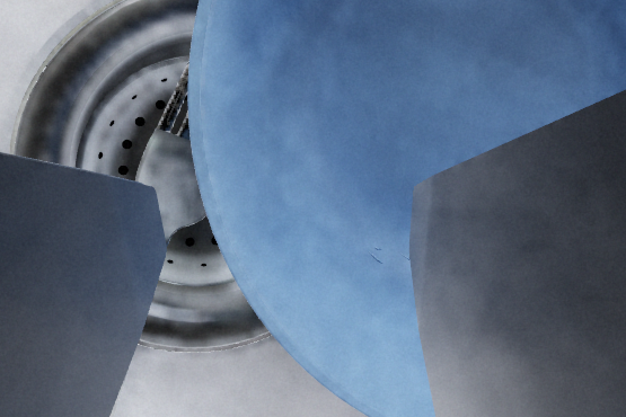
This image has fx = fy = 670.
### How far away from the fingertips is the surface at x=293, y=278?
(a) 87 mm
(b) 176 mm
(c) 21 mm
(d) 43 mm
a

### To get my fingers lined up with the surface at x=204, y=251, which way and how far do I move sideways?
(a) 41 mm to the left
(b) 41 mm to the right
a

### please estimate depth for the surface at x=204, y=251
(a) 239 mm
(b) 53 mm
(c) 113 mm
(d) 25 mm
a

